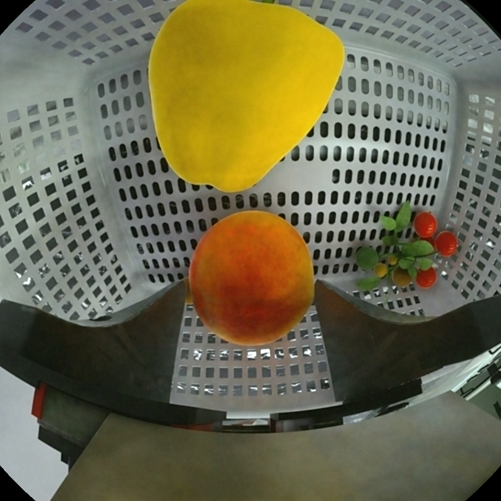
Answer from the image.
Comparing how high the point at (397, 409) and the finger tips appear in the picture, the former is lower.
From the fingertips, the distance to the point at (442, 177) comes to 176 mm.
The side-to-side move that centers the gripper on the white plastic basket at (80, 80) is 111 mm left.
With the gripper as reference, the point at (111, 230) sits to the left.
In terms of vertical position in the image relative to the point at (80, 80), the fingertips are further down.
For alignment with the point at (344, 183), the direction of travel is right.
